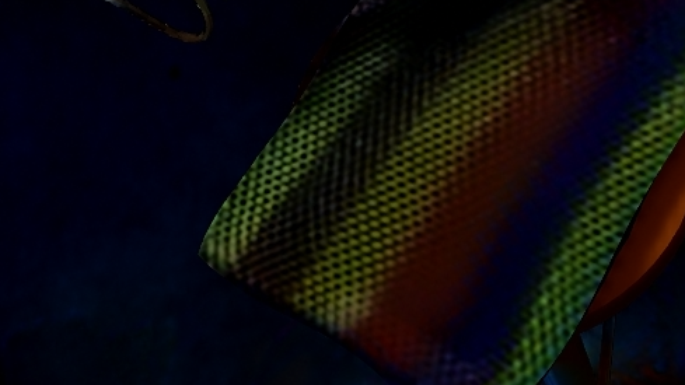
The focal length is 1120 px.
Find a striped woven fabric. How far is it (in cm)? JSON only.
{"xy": [397, 158], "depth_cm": 83.3}
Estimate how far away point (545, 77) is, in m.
0.818
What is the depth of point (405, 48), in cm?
87.0
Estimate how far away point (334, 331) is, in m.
0.806
